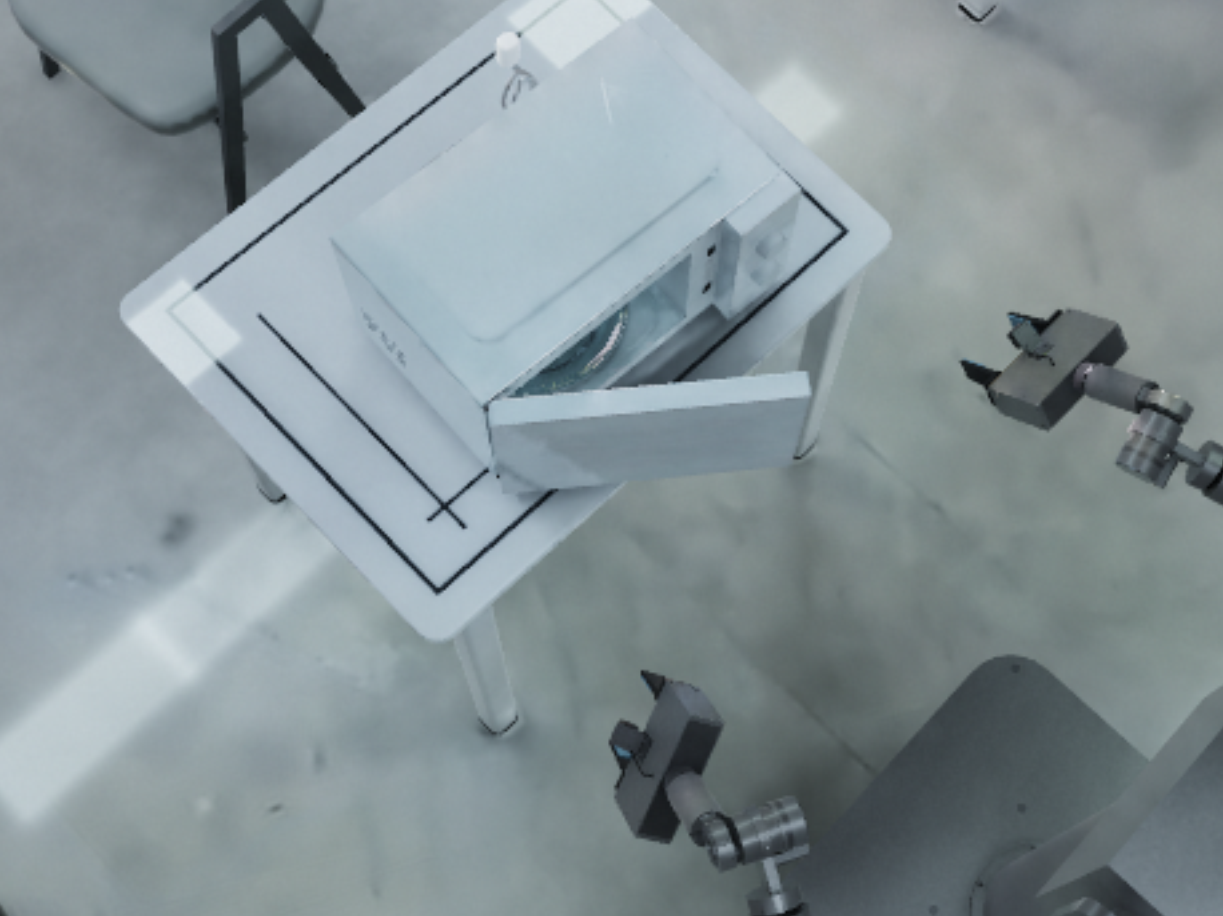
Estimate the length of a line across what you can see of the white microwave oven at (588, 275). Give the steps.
True span ≈ 53.2 cm
Edge pixels: (457, 141), (775, 467)
Span in pixels = √((775 - 457)² + (467 - 141)²) = 455 px
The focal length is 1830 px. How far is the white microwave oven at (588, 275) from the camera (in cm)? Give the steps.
Depth = focal length · true span / span in pixels = 1830 · 53.2 / 455 = 214.0 cm
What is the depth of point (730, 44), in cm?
334.3
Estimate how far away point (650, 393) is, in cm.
200.5
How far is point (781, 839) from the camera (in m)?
1.83
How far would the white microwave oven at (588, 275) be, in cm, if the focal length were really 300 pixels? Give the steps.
Depth = focal length · true span / span in pixels = 300 · 53.2 / 455 = 35.1 cm
